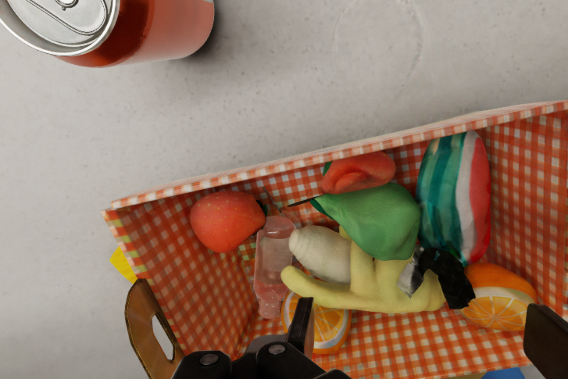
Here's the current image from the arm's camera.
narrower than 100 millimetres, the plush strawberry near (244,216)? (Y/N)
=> Y
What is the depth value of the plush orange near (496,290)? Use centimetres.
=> 24.0
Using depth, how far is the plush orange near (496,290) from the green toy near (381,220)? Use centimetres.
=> 9.0
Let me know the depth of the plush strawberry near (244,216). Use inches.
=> 10.0
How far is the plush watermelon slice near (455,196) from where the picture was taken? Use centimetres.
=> 23.4
